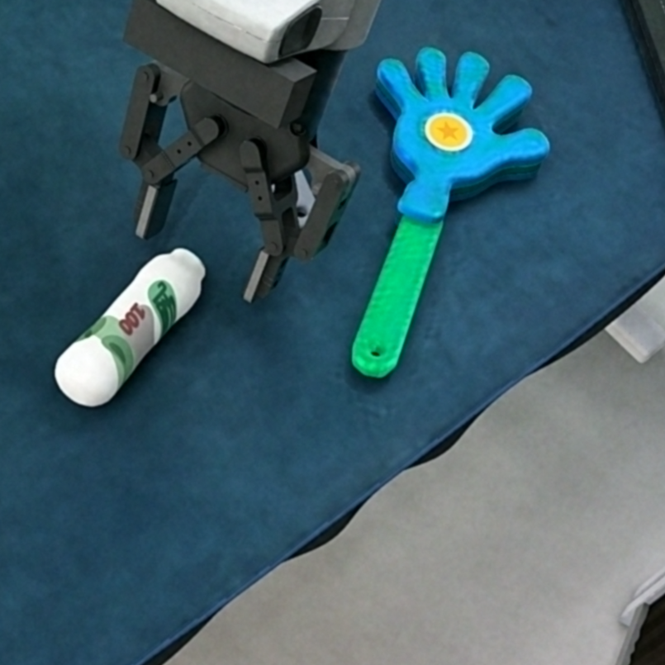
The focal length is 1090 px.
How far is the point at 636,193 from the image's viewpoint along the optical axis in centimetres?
75.9

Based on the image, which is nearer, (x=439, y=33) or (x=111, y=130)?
(x=111, y=130)

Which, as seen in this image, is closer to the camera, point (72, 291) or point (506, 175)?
point (72, 291)

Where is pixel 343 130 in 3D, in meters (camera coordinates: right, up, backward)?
(0.008, 0.139, -0.757)

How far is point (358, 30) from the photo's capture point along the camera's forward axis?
560 millimetres

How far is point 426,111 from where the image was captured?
0.74 meters

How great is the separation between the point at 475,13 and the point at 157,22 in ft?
1.21

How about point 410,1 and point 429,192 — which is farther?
point 410,1

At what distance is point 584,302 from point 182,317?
259 mm

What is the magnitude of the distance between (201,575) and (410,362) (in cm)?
18.3

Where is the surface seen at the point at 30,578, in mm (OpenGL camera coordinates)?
(-160, -131, -581)

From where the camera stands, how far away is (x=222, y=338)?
66.5 centimetres

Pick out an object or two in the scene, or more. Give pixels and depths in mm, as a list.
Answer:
- white bottle (165,292): 635 mm

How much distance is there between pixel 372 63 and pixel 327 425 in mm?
291

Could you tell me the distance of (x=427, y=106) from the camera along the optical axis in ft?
2.44

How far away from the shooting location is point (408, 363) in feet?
2.20

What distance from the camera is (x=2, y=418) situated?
62.4cm

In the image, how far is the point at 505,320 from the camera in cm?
69.5
